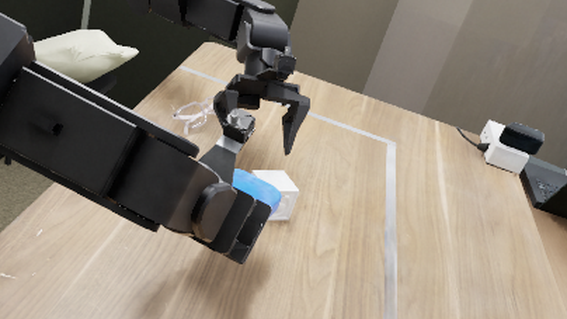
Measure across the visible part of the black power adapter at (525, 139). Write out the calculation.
Actual span ≈ 8.0 cm
Edges: (502, 131), (541, 145)
Span in the image = √((541 − 502)² + (145 − 131)²) = 41 px
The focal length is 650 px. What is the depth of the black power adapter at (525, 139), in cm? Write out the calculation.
Distance = focal length × actual span / span in the image = 650 × 8.0 / 41 = 126.8 cm
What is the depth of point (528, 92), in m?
2.488
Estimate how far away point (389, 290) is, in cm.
86.5
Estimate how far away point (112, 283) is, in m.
0.733
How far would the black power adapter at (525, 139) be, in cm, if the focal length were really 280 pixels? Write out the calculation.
Distance = focal length × actual span / span in the image = 280 × 8.0 / 41 = 54.6 cm
